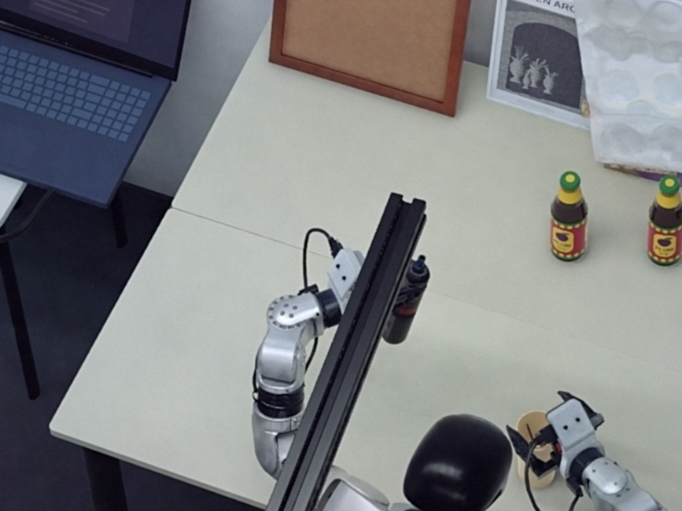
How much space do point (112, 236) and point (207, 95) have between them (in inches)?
17.87

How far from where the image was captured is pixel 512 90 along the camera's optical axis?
502.9 cm

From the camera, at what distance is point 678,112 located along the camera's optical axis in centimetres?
483.2

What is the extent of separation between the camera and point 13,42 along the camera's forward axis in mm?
5342

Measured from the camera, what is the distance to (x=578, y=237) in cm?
484.5

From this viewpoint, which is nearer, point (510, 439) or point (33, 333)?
point (510, 439)

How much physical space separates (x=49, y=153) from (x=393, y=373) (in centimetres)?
72.9

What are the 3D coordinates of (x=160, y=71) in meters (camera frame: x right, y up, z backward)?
(-0.275, 0.280, -5.291)

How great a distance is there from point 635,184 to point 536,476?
0.603 meters

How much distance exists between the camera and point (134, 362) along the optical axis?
4.838 metres

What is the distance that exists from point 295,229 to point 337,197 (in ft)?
0.266

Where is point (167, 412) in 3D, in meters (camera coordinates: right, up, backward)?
(-0.238, -0.216, -4.792)

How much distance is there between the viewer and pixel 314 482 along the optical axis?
3525 millimetres

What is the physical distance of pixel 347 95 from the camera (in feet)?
16.646

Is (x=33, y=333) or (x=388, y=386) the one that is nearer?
(x=388, y=386)

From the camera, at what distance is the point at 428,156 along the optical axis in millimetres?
5009

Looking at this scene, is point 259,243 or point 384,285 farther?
point 259,243
